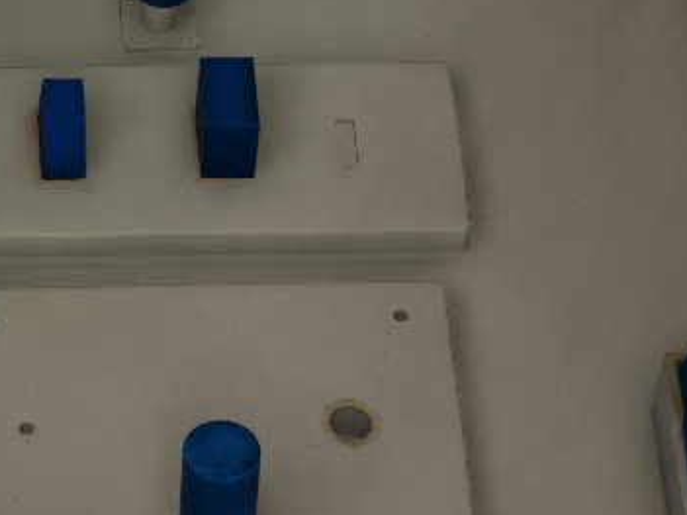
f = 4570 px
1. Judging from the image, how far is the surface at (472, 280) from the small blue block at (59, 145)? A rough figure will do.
Estimated: 10 centimetres.
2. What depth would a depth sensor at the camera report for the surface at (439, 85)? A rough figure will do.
That's 104 centimetres.
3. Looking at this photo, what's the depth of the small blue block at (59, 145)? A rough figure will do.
101 centimetres.
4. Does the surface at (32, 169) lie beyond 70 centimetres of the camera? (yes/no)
yes
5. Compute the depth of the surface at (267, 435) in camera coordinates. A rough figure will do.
98 centimetres, roughly.
